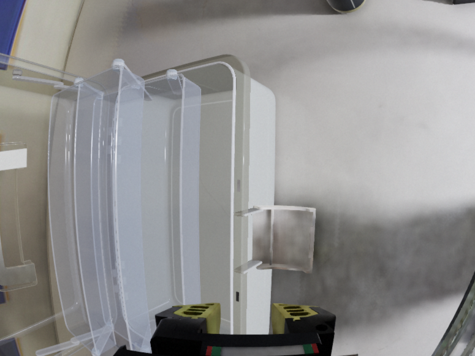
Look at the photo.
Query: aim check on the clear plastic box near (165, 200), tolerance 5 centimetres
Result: nope
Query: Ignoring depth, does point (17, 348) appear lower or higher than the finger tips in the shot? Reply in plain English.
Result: In the shot, point (17, 348) appears lower than the finger tips.
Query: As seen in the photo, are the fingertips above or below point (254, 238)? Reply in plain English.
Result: In the photo, the fingertips are below point (254, 238).
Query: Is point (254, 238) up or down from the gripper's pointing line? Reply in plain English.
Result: To aim directly at point (254, 238), the end effector must shift, in its own frame, up.
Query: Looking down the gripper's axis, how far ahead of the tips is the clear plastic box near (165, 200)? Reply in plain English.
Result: 3.7 centimetres along the approach axis.
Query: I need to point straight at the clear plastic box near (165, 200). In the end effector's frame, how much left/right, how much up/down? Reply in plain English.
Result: Go 6.4 centimetres to the left and 7.2 centimetres up.
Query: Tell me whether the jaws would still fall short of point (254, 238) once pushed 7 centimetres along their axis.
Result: nope
